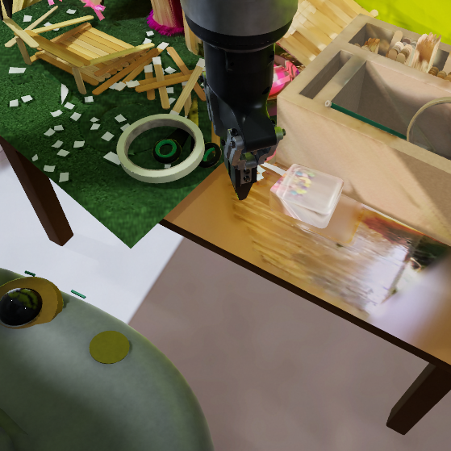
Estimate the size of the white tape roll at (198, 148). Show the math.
Physical size ~ 9.8 cm
Edge pixels: (116, 148), (204, 148)
Apparent size = 204 - 116 = 88 px
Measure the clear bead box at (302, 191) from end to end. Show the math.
Physical size ~ 6.9 cm
Edge pixels: (276, 182), (336, 205)
Apparent size = sqrt((336 - 276)**2 + (205 - 182)**2) = 64 px
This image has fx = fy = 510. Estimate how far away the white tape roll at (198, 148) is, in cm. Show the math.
Distance = focal length * physical size / apparent size = 510 * 9.8 / 88 = 56.8 cm
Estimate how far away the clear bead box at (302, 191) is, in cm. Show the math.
Distance = focal length * physical size / apparent size = 510 * 6.9 / 64 = 55.0 cm
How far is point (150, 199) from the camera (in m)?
0.547
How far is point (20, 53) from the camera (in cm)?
67.2
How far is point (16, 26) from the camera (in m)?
0.603
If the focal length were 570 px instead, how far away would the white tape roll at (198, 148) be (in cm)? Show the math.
Distance = focal length * physical size / apparent size = 570 * 9.8 / 88 = 63.5 cm
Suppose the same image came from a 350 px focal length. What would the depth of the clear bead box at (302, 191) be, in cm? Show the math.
Distance = focal length * physical size / apparent size = 350 * 6.9 / 64 = 37.7 cm
